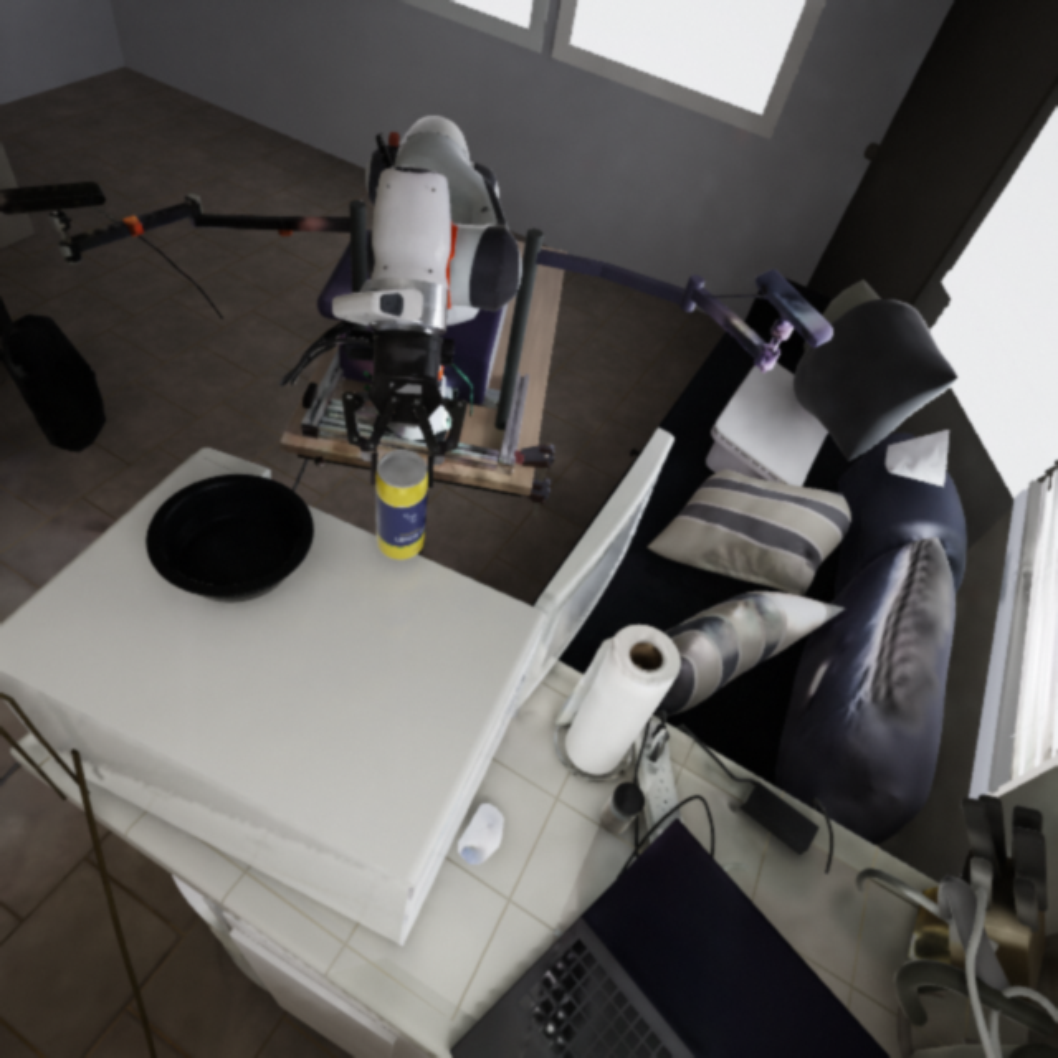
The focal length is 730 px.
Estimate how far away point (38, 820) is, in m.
1.79
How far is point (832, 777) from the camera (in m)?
1.38
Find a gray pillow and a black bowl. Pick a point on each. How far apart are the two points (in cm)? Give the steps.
Gray pillow: at (860, 402), depth ≈ 192.8 cm
Black bowl: at (210, 524), depth ≈ 91.2 cm
Gap in the image plane ≈ 131.1 cm
Depth gap = 192.8 − 91.2 = 101.6 cm
Distance = √(gap in the image plane² + depth gap²) = √(131.1² + 101.6²) = 165.9 cm
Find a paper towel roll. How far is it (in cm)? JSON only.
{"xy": [615, 688], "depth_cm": 93.5}
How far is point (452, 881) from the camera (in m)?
0.99
